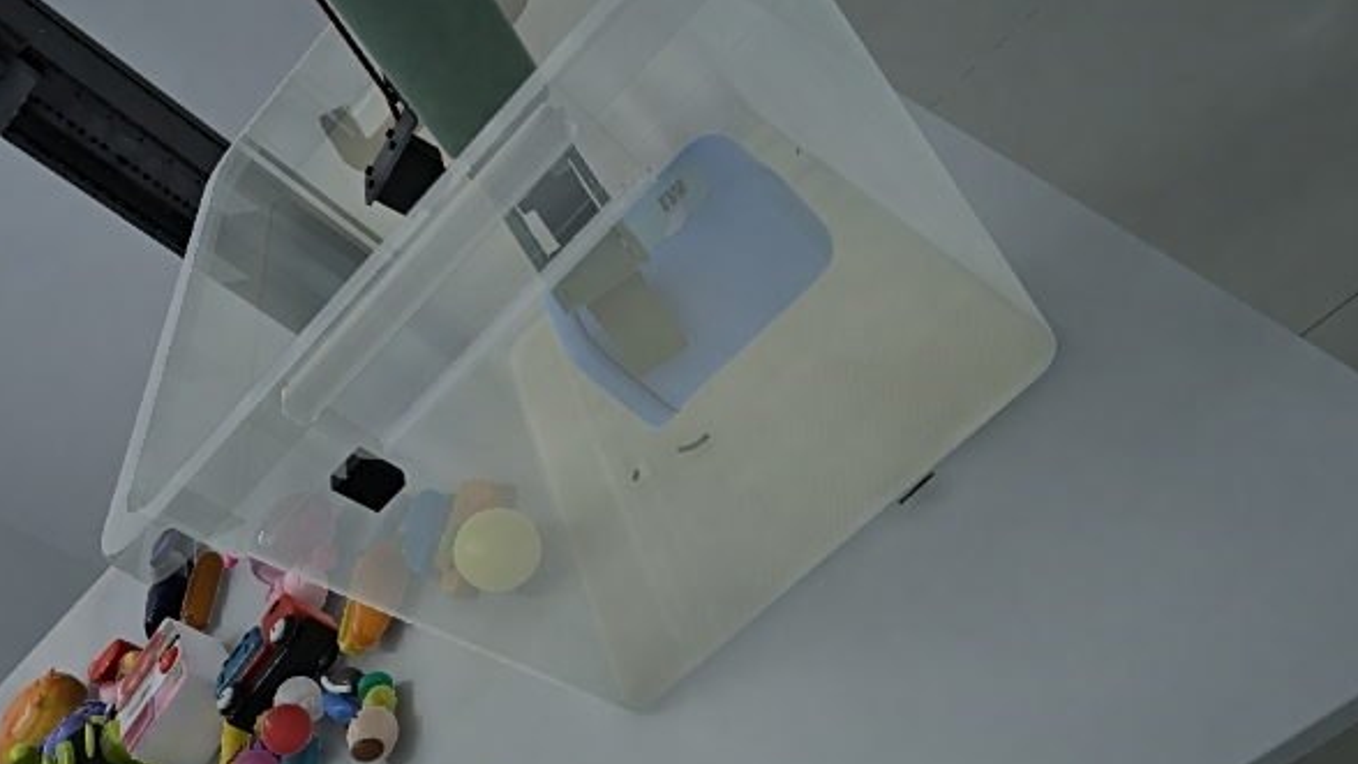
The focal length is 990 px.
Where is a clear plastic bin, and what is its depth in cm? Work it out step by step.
Pixel: (622, 377)
Opposite edges: (227, 553), (851, 25)
Size in pixels = sqrt((851 - 227)^2 + (553 - 25)^2) = 817 px
Physical size ≈ 24.4 cm
Distance = focal length * physical size / size in pixels = 990 * 24.4 / 817 = 29.6 cm
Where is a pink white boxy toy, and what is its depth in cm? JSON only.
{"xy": [181, 718], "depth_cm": 67.5}
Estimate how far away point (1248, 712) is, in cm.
26.3
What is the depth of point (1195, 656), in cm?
28.0
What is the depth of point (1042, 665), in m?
0.309
